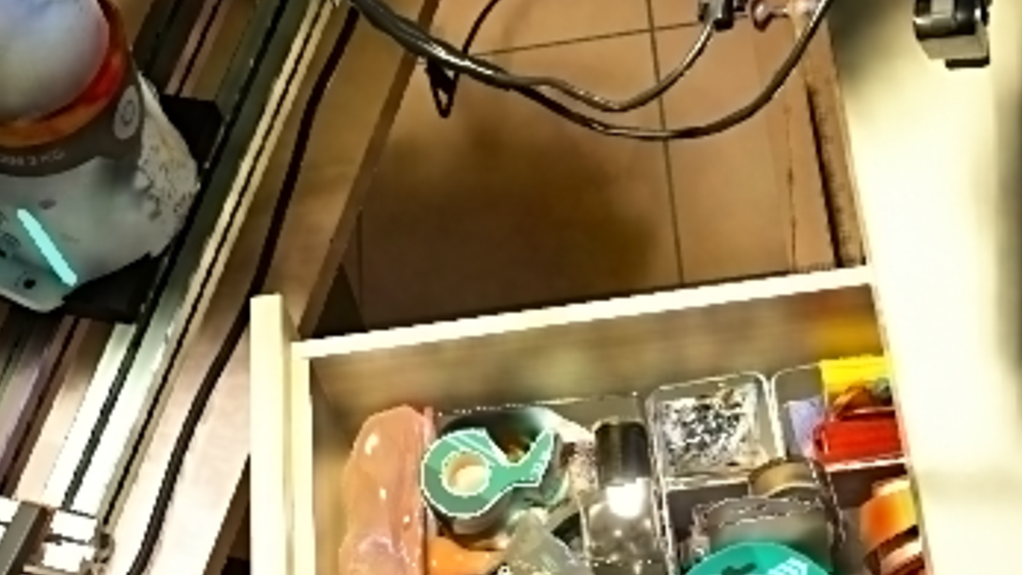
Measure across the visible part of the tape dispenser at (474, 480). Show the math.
Real span ≈ 8.3 cm
Opposite edges: (418, 480), (552, 480)
Apparent span = 552 - 418 = 134 px
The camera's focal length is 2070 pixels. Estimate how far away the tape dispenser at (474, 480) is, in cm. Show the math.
Depth = focal length * real span / apparent span = 2070 * 8.3 / 134 = 128.2 cm
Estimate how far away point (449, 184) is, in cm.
238.3
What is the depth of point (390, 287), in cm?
232.6
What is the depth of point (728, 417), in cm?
130.6
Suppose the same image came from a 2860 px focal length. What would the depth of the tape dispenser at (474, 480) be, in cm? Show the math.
Depth = focal length * real span / apparent span = 2860 * 8.3 / 134 = 177.1 cm
